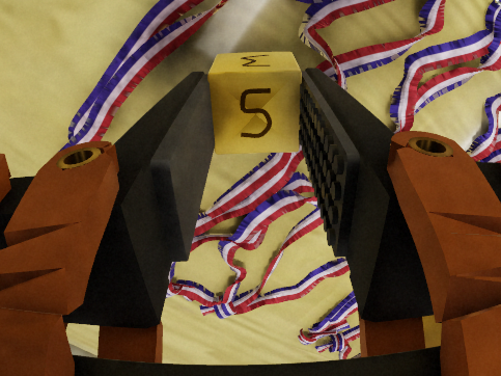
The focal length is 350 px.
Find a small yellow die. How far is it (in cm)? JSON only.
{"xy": [263, 96], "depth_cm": 9.5}
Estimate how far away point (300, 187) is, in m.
0.149
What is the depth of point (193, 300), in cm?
20.5
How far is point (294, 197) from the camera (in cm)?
14.8
